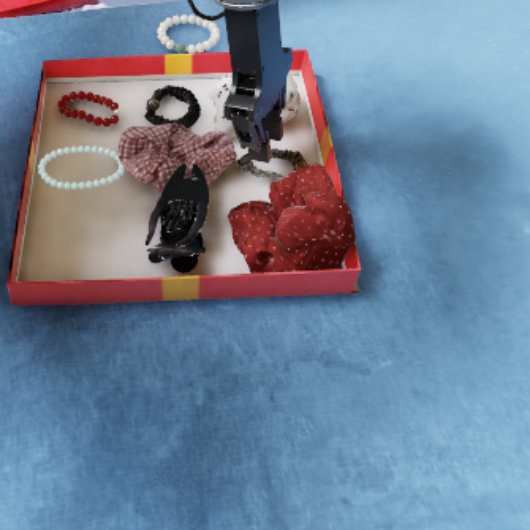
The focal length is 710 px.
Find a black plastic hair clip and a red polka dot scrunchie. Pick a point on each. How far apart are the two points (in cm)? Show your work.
Black plastic hair clip: at (187, 252), depth ≈ 53.1 cm
Red polka dot scrunchie: at (314, 212), depth ≈ 52.4 cm
Difference in the image plane ≈ 9.8 cm
Depth difference = 53.1 - 52.4 = 0.7 cm
Total distance = √(difference in the image plane² + depth difference²) = √(9.8² + 0.7²) = 9.8 cm
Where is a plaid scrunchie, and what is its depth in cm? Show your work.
Location: (135, 152)
Edges: (121, 163), (235, 150)
Size in the image = √((235 - 121)² + (163 - 150)²) = 115 px
Actual size ≈ 10.1 cm
Distance = focal length × actual size / size in the image = 710 × 10.1 / 115 = 62.4 cm
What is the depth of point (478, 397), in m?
0.499
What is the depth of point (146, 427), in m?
0.478
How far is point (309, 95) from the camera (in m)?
0.689
